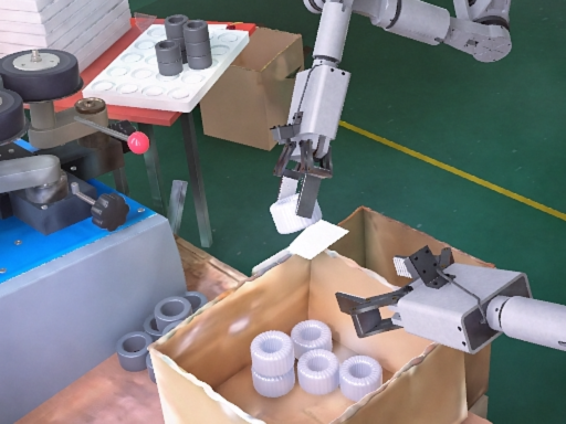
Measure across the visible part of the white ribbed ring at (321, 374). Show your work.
Actual span ~ 7.1 cm
Edges: (318, 348), (318, 395)
Span in pixels = 395 - 348 = 47 px
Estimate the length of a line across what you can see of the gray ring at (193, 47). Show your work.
Actual span ~ 6.2 cm
Edges: (185, 49), (210, 46)
Span in pixels = sqrt((210 - 185)**2 + (49 - 46)**2) = 25 px
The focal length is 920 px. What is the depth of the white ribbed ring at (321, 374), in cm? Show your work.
Distance = focal length * actual span / span in pixels = 920 * 7.1 / 47 = 139.0 cm
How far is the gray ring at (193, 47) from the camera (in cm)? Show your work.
Distance = focal length * actual span / span in pixels = 920 * 6.2 / 25 = 228.2 cm
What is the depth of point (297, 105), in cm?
128.6
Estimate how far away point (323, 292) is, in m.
1.47
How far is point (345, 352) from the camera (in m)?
1.48
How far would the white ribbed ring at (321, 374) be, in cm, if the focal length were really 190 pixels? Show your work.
Distance = focal length * actual span / span in pixels = 190 * 7.1 / 47 = 28.7 cm
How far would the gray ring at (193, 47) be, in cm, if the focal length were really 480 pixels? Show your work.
Distance = focal length * actual span / span in pixels = 480 * 6.2 / 25 = 119.0 cm
